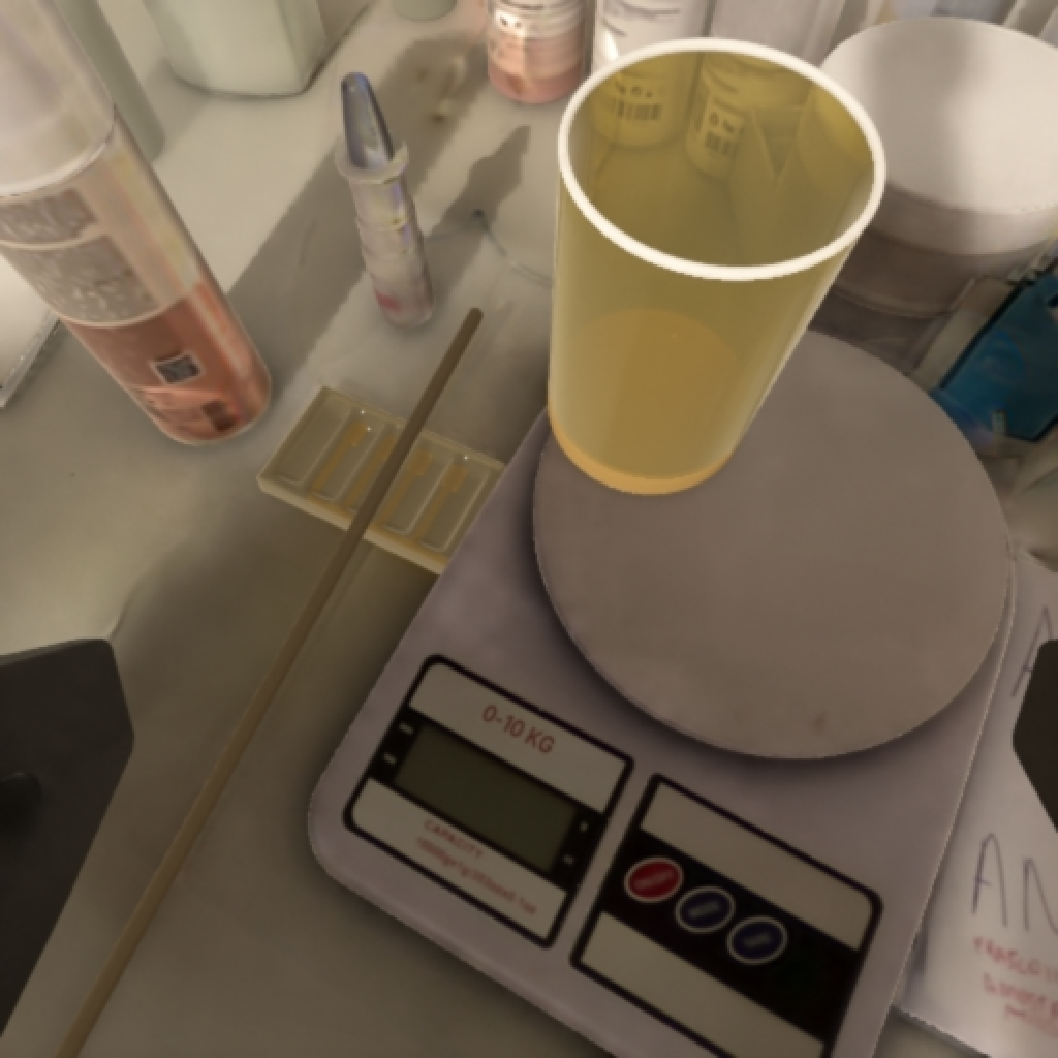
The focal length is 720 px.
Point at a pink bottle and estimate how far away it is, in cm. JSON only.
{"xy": [83, 242], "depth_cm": 18.7}
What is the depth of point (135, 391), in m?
0.248
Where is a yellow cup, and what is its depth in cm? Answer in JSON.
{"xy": [711, 267], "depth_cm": 13.5}
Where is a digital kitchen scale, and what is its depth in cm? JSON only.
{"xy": [720, 782], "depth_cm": 20.9}
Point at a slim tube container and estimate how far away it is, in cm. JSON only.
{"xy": [385, 205], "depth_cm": 24.6}
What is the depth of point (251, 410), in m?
0.277
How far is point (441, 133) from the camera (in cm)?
34.9
